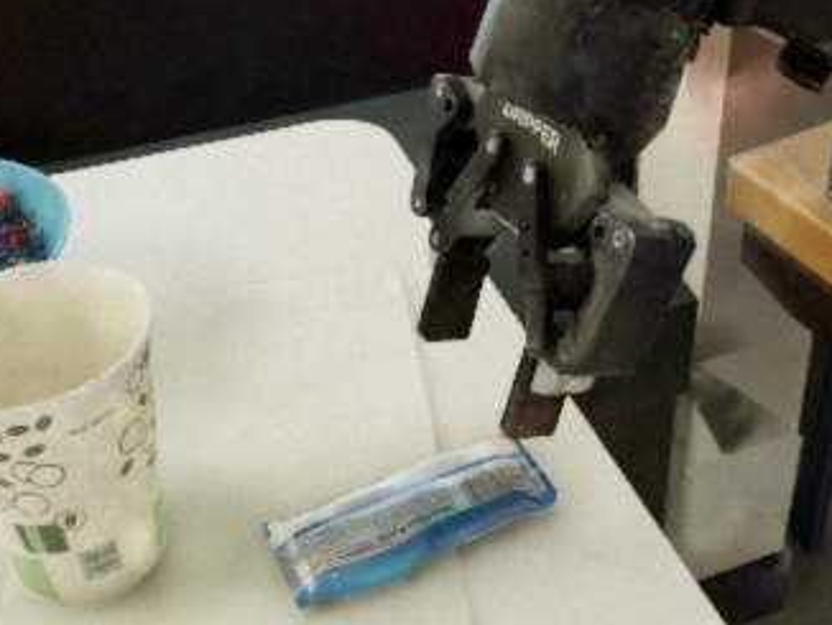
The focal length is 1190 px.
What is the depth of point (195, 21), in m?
1.246
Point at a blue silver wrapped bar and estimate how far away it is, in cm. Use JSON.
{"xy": [463, 493], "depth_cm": 48.9}
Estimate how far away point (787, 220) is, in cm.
64.1
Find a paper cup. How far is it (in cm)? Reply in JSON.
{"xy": [31, 417], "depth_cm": 39.6}
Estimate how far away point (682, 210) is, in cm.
104.1
